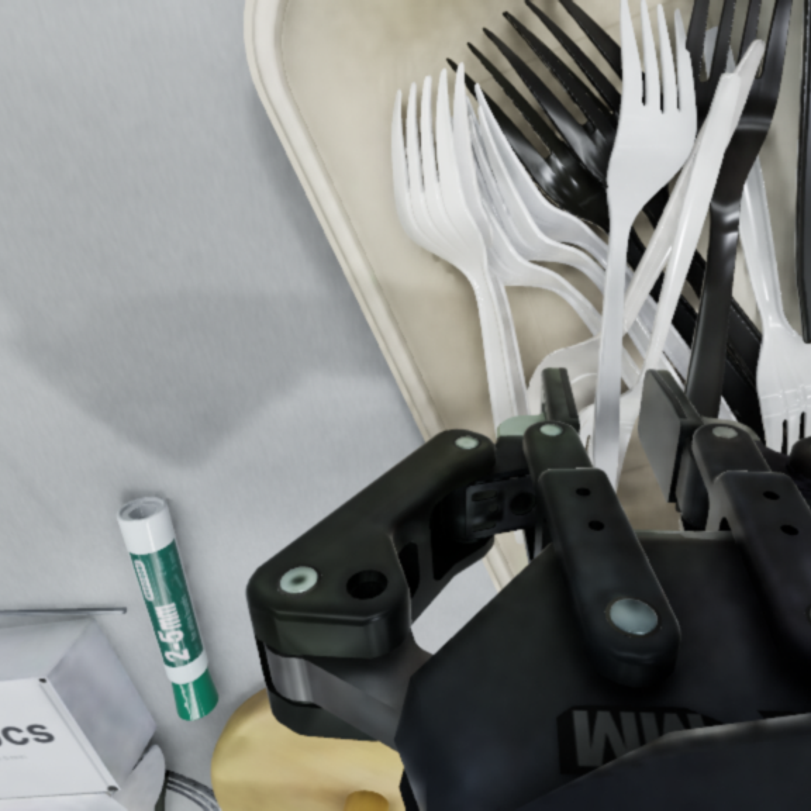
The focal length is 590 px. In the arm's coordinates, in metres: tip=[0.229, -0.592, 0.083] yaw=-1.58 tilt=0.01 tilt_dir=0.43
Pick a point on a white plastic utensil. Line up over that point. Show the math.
White plastic utensil: pixel (632, 302)
Spot straight below the gripper: (596, 384)
Gap right in the picture ~ 0.011 m
Gap up in the picture ~ 0.023 m
Picture right, in the arm's axes = (cos(yaw), sin(yaw)) = (cos(-1.58), sin(-1.58)) = (-0.009, -1.000)
Picture up, in the arm's axes = (-sin(yaw), cos(yaw)) = (1.000, -0.009)
Move = gap right * picture right + gap up * picture up = 0.011 * (-0.009, -1.000) + 0.023 * (1.000, -0.009) = (0.023, -0.011) m
Goal = tip + move = (0.229, -0.592) + (0.023, -0.011) = (0.252, -0.603) m
Length of the move = sqrt(0.023**2 + (-0.011)**2) = 0.025 m
Lined up already (within 0.02 m)? 0.025 >= 0.02, so no
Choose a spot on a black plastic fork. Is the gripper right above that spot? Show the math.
Black plastic fork: pixel (580, 202)
Spot straight below the gripper: (596, 384)
Gap right in the picture ~ -0.006 m
Gap up in the picture ~ 0.052 m
Picture right, in the arm's axes = (cos(yaw), sin(yaw)) = (cos(-1.58), sin(-1.58)) = (-0.009, -1.000)
Picture up, in the arm's axes = (-sin(yaw), cos(yaw)) = (1.000, -0.009)
Move = gap right * picture right + gap up * picture up = -0.006 * (-0.009, -1.000) + 0.052 * (1.000, -0.009) = (0.052, 0.006) m
Goal = tip + move = (0.229, -0.592) + (0.052, 0.006) = (0.281, -0.586) m
Length of the move = sqrt(0.052**2 + 0.006**2) = 0.052 m
Lined up (within 0.02 m)? 0.052 >= 0.02, so no
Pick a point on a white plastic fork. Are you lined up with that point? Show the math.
White plastic fork: pixel (439, 218)
Spot straight below the gripper: (596, 384)
Gap right in the picture ~ -0.046 m
Gap up in the picture ~ 0.050 m
Picture right, in the arm's axes = (cos(yaw), sin(yaw)) = (cos(-1.58), sin(-1.58)) = (-0.009, -1.000)
Picture up, in the arm's axes = (-sin(yaw), cos(yaw)) = (1.000, -0.009)
Move = gap right * picture right + gap up * picture up = -0.046 * (-0.009, -1.000) + 0.050 * (1.000, -0.009) = (0.050, 0.046) m
Goal = tip + move = (0.229, -0.592) + (0.050, 0.046) = (0.279, -0.546) m
Length of the move = sqrt(0.050**2 + 0.046**2) = 0.068 m
Lined up (within 0.02 m)? 0.068 >= 0.02, so no
